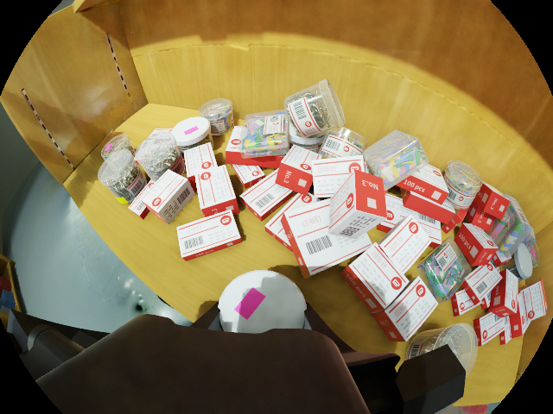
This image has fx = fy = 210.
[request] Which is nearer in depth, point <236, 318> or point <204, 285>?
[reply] point <236, 318>
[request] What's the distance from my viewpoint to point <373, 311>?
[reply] 159 millimetres
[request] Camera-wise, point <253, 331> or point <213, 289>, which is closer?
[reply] point <253, 331>
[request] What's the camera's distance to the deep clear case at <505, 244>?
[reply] 143 millimetres
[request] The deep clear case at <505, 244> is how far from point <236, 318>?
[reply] 328 millimetres
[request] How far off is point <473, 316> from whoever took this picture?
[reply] 143 millimetres
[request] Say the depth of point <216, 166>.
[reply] 228 millimetres
